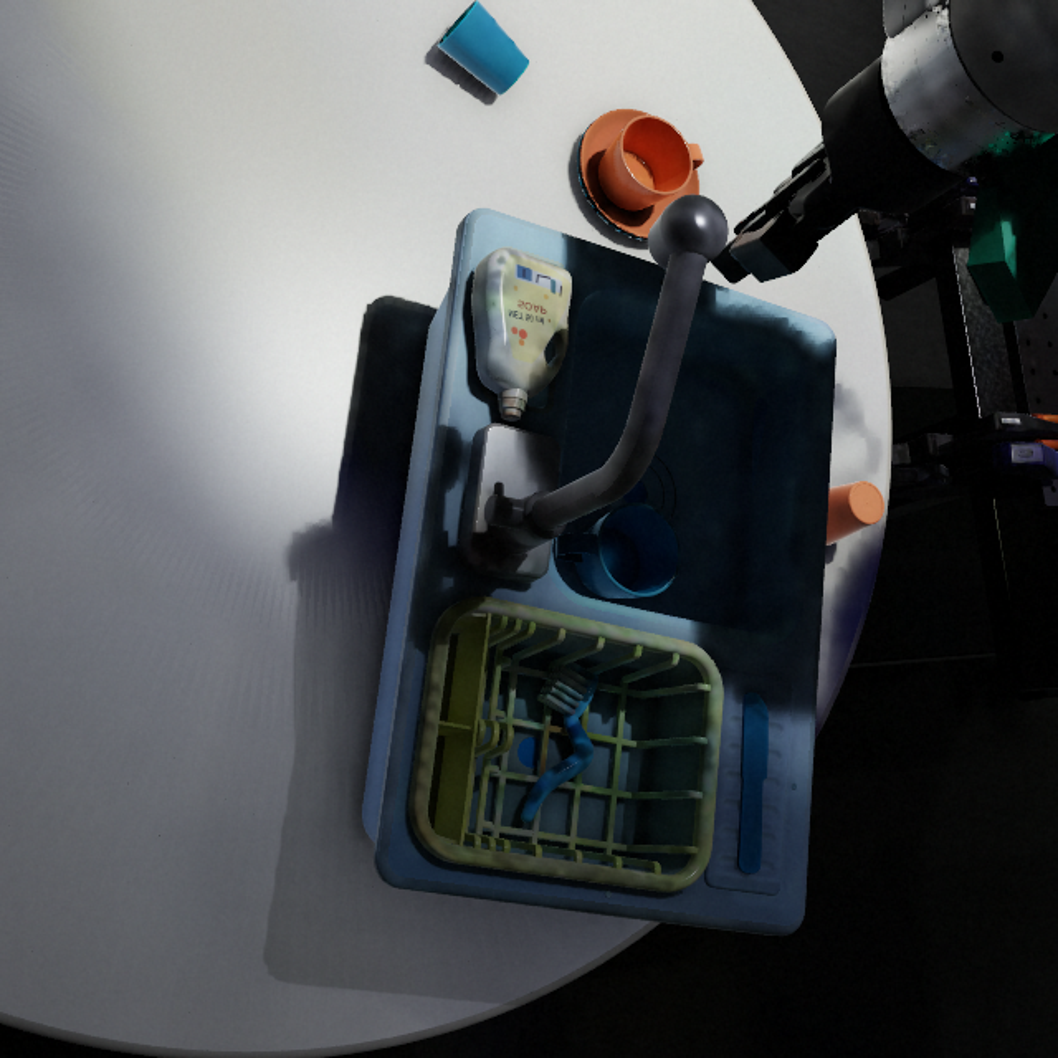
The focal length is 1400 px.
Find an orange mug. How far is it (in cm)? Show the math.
Position in the image: (657, 166)
Endpoints: (616, 206), (676, 128)
Apparent size = sqrt((676 - 616)^2 + (206 - 128)^2) = 98 px
Physical size: about 6.6 cm
Distance = focal length * physical size / apparent size = 1400 * 6.6 / 98 = 94.3 cm
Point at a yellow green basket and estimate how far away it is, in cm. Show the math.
Position in the image: (438, 782)
Endpoints: (553, 875), (588, 619)
Apparent size = sqrt((588 - 553)^2 + (875 - 619)^2) = 258 px
Physical size: about 14.1 cm
Distance = focal length * physical size / apparent size = 1400 * 14.1 / 258 = 76.5 cm
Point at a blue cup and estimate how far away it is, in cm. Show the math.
Position in the image: (470, 32)
Endpoints: (466, 69), (505, 31)
Apparent size = sqrt((505 - 466)^2 + (69 - 31)^2) = 54 px
Physical size: about 3.6 cm
Distance = focal length * physical size / apparent size = 1400 * 3.6 / 54 = 93.3 cm
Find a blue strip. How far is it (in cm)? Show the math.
Position in the image: (751, 779)
Endpoints: (750, 874), (756, 692)
Apparent size = sqrt((756 - 750)^2 + (874 - 692)^2) = 182 px
Physical size: about 10.4 cm
Distance = focal length * physical size / apparent size = 1400 * 10.4 / 182 = 80.0 cm
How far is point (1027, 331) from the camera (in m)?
1.18
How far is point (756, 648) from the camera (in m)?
0.84
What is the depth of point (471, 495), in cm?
76.6
